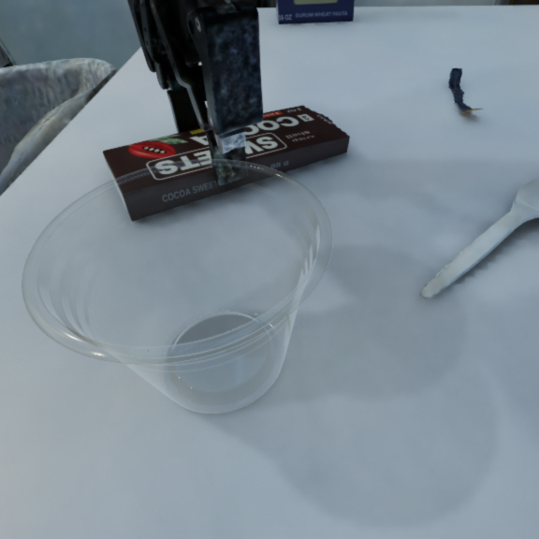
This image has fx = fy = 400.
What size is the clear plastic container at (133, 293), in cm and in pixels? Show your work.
Actual span ≈ 8.9 cm
Edge pixels: (66, 206), (294, 320)
Apparent span = √((294 - 66)² + (320 - 206)²) = 255 px
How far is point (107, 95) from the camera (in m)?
0.399
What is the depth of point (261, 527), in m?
0.136
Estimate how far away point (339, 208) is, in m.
0.263
